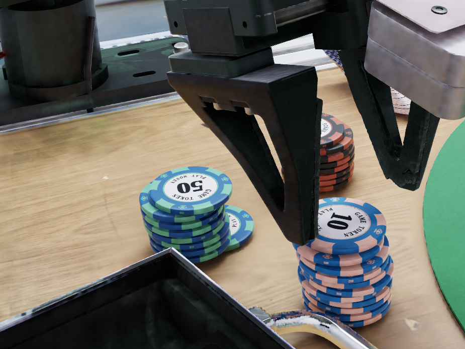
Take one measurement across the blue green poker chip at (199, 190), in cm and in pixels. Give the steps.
Actual size ~ 4.0 cm
Edge pixels: (148, 190), (232, 190)
Size in pixels = 232 - 148 = 84 px
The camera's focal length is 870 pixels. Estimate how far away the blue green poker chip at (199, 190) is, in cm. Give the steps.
Depth = focal length * actual size / size in pixels = 870 * 4.0 / 84 = 41.4 cm
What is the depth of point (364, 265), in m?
0.357
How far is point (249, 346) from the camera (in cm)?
33.0
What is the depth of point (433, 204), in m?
0.448
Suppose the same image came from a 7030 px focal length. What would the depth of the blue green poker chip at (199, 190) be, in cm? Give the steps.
Depth = focal length * actual size / size in pixels = 7030 * 4.0 / 84 = 334.8 cm
